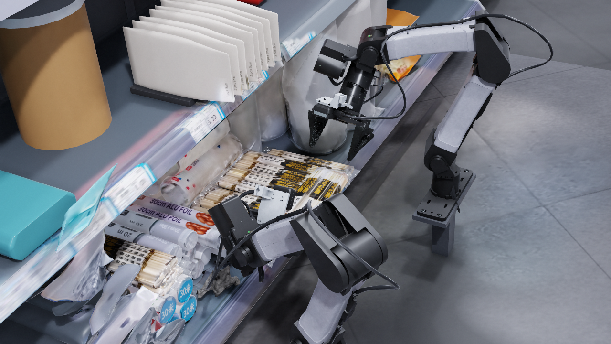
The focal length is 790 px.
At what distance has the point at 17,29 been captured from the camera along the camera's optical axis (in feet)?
4.08

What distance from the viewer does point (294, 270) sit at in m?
1.93

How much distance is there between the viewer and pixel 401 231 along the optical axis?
6.625 feet

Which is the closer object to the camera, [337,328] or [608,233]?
[337,328]

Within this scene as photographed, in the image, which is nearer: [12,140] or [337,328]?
[337,328]

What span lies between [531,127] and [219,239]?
3.893ft

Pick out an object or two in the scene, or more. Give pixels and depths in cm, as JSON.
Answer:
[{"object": "display tray", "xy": [171, 98], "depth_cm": 147.5}, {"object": "teal pack", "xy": [26, 223], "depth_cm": 113.7}, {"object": "thin white panels", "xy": [173, 69], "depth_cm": 143.7}]

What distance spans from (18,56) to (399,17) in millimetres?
1326

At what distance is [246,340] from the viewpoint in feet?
5.75

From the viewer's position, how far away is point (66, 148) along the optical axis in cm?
137.8

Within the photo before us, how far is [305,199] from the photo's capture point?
1623 millimetres

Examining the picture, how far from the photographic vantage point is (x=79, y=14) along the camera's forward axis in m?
1.29

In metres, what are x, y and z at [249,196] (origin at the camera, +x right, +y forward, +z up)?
(-0.124, 1.756, -0.053)

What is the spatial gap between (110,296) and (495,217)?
1099mm

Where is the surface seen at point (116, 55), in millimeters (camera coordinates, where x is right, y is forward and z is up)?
(-397, 1660, 244)

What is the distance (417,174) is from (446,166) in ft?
1.53

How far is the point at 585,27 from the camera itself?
113.72 inches

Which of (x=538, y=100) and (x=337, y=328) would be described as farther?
(x=538, y=100)
